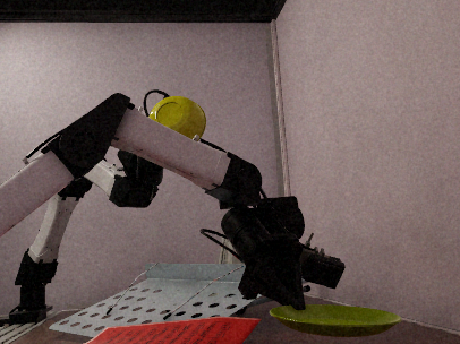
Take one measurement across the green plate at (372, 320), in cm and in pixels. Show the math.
Physical size ≈ 13.7 cm
Edges: (278, 320), (400, 320)
Size in pixels = 400 − 278 = 122 px
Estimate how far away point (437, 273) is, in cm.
84.4
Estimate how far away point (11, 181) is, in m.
0.679
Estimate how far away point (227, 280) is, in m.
1.044
